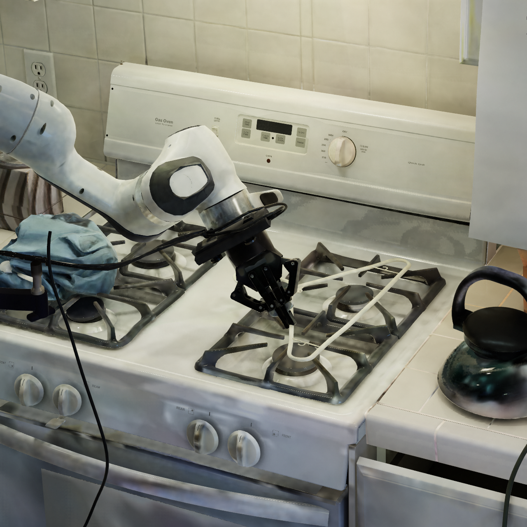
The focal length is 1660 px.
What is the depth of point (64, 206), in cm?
317.5
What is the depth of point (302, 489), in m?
2.57
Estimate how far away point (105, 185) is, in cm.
263.6
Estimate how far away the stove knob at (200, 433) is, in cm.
255.7
